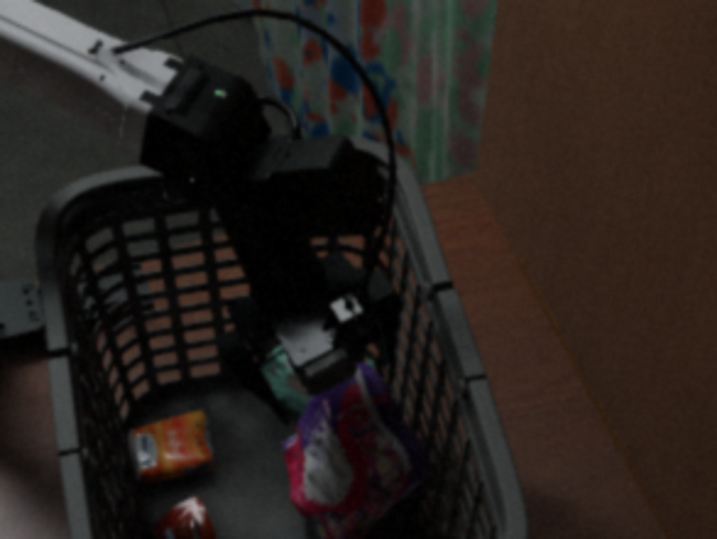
more distant of the surface at column 292, row 336 / the surface at column 517, row 3: surface at column 517, row 3
the surface at column 365, row 20 or the surface at column 657, row 513 farther away: surface at column 365, row 20
farther object (the surface at column 627, row 94 | the surface at column 1, row 417): surface at column 1, row 417
camera depth of the surface at column 113, row 452 (metres): 1.3
